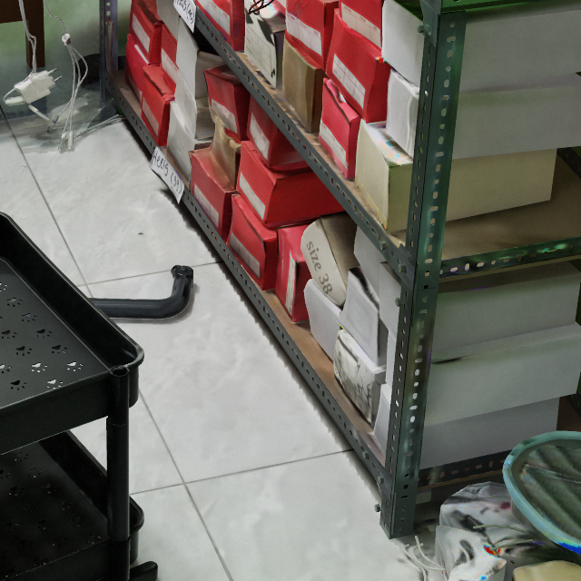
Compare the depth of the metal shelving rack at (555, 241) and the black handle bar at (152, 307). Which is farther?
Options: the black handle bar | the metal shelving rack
the black handle bar
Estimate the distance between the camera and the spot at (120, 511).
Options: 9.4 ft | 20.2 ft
9.4 ft
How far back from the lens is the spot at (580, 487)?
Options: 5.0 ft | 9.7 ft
9.7 ft
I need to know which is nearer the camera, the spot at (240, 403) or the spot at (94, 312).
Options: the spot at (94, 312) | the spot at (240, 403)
the spot at (94, 312)
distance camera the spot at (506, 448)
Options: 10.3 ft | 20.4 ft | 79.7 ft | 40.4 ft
10.3 ft
